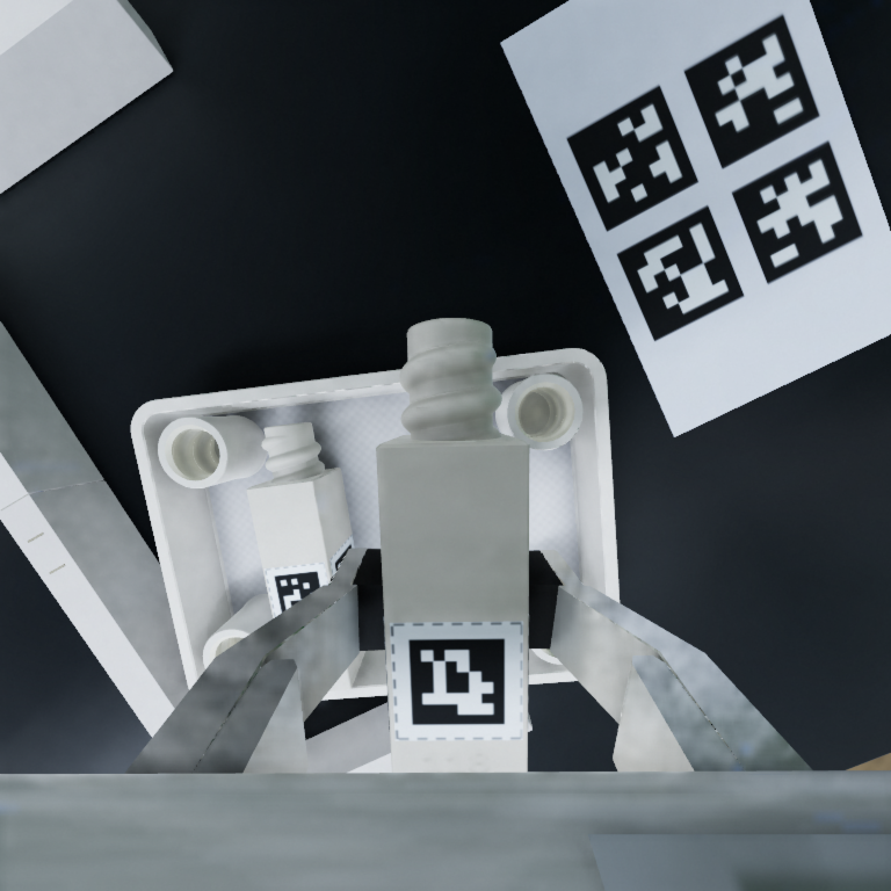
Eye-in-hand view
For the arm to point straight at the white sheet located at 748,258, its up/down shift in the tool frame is 112 millimetres up.
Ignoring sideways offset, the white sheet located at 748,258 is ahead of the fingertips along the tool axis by 91 millimetres.
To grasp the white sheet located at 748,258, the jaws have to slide right.
